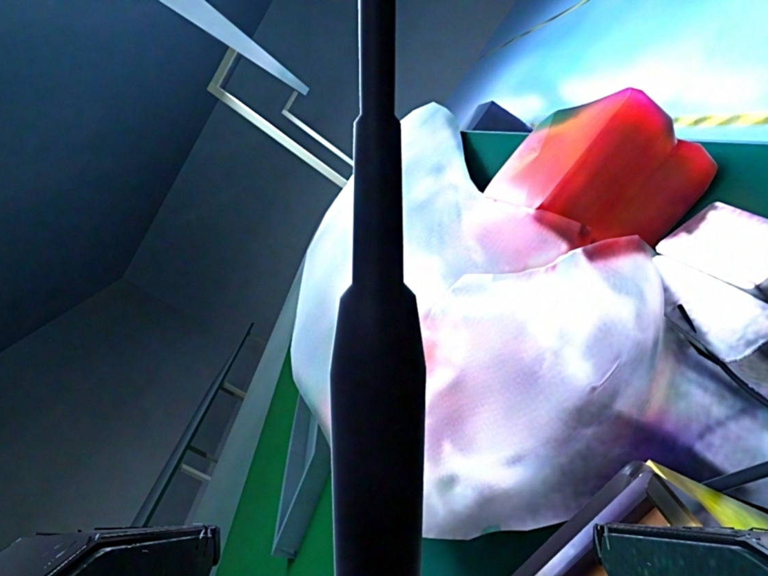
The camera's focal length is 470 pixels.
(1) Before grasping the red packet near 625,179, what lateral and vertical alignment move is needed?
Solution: Right by 16.0 cm; up by 12.3 cm.
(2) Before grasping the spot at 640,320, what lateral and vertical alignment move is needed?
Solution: Right by 9.6 cm; up by 3.1 cm.
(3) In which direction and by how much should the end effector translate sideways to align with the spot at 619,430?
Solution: Right by 9.5 cm.
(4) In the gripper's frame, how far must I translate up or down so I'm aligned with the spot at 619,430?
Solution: Down by 1.5 cm.
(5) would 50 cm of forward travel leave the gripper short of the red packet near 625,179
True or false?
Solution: False.
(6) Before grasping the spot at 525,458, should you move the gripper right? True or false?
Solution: True.
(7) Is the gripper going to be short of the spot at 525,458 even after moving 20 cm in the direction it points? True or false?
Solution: False.
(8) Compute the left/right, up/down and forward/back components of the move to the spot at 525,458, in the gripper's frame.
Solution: Right by 5.6 cm; down by 2.7 cm; forward by 12.4 cm.
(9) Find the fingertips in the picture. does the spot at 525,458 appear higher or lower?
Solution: Higher.
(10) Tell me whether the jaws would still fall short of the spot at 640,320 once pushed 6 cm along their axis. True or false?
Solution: True.
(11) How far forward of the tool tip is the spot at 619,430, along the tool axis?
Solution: 12.3 cm.
